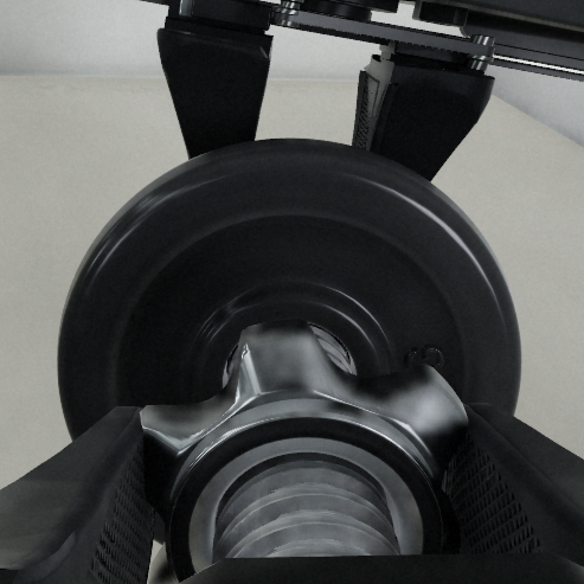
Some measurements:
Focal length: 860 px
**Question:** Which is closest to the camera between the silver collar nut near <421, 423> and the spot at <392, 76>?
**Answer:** the silver collar nut near <421, 423>

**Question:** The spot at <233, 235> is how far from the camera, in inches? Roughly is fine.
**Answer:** ~6 in

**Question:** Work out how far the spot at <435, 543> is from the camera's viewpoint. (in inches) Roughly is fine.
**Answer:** ~4 in

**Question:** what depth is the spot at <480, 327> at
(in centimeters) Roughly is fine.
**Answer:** ~16 cm

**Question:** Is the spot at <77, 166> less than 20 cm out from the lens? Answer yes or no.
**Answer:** no

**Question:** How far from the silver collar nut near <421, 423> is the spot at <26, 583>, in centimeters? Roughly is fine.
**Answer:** ~7 cm

